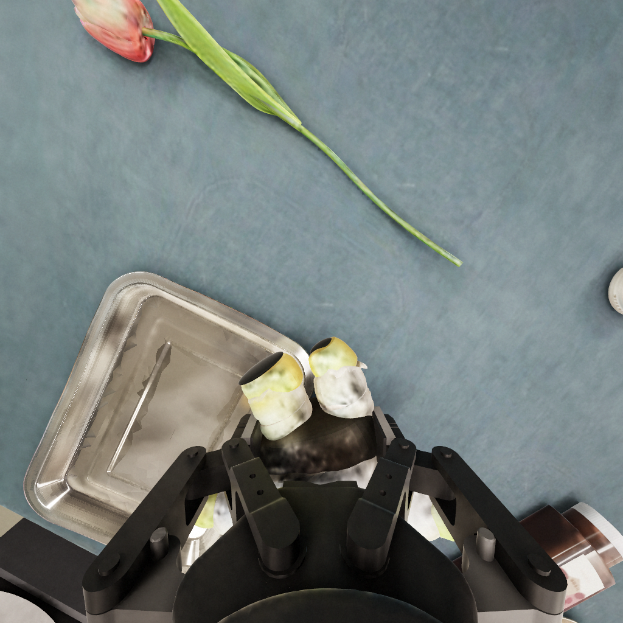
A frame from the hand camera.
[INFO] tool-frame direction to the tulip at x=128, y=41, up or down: up
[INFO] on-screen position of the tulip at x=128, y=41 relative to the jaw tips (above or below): above
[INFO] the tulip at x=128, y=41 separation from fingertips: 11.4 in
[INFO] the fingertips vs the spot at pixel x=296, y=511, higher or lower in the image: higher
